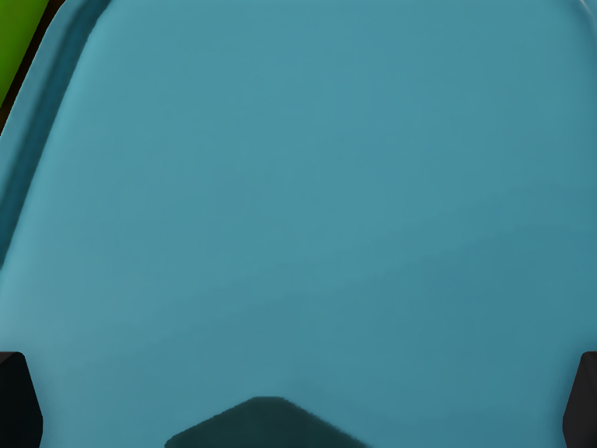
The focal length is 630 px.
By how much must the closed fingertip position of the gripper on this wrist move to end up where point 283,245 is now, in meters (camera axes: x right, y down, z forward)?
(-0.003, -0.018, 0.022)

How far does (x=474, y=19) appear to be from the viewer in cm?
11.8

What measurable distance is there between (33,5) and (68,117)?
1.29 inches

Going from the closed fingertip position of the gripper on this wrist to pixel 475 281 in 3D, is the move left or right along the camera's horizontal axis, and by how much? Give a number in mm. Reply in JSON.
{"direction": "right", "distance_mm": 27}

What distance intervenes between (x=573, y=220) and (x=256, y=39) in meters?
0.067

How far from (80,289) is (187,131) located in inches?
1.34

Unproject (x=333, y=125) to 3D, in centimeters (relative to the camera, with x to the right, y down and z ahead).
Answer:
(0.6, -1.8, 11.3)

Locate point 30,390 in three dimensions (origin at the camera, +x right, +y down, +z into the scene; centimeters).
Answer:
(-3.5, 2.2, 8.2)

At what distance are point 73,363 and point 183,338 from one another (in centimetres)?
1.9

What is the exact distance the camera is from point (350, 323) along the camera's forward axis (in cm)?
9.9

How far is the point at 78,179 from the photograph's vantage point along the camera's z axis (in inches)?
4.56

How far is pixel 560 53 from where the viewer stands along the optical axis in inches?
4.45

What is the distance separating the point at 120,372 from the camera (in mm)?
101

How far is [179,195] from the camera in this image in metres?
0.112

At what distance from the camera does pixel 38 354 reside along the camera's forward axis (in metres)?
0.104

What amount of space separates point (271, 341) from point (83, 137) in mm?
54

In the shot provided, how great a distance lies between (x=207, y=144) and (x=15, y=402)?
0.055m

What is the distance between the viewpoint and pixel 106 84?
0.124 metres

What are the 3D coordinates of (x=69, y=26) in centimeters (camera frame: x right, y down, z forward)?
(-4.6, -4.0, 12.7)

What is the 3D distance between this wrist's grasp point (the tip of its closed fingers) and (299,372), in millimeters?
13

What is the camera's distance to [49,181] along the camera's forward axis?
11.7cm
